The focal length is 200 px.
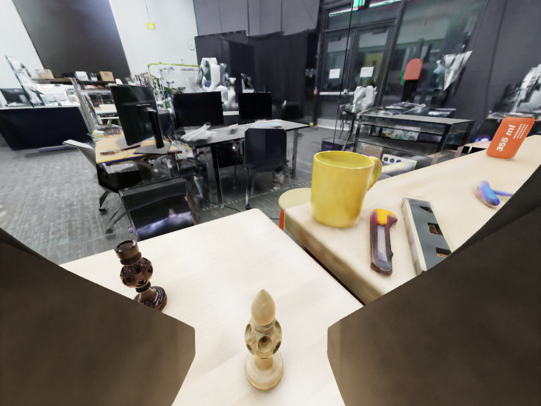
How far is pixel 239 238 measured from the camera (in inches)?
11.71

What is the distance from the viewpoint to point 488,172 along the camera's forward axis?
0.538 m

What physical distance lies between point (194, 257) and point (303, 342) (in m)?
0.163

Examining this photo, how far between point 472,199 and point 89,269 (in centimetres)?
65.1

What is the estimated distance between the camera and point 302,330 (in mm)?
182

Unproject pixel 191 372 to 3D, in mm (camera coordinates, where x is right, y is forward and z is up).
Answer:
(-61, 155, -130)

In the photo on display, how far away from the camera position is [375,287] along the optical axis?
0.225 metres

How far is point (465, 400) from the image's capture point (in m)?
0.025

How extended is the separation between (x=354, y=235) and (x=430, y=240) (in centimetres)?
9.1

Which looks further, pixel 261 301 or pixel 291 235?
pixel 291 235

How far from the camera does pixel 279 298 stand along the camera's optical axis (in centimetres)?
21.1

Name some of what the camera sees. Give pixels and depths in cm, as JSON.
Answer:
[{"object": "box cutter", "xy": [380, 226], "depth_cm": 29.9}, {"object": "orange soda can", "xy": [507, 141], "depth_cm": 62.0}, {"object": "yellow mug", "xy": [348, 185], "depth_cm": 27.6}]

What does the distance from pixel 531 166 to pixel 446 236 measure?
0.628m

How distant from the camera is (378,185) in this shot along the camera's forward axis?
46.4 cm

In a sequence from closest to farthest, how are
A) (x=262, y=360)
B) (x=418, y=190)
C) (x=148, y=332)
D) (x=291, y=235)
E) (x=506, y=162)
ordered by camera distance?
(x=148, y=332)
(x=262, y=360)
(x=291, y=235)
(x=418, y=190)
(x=506, y=162)

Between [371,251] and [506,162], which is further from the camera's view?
[506,162]

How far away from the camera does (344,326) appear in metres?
0.061

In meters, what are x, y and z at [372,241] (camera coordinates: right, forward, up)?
(0.137, 0.271, -0.052)
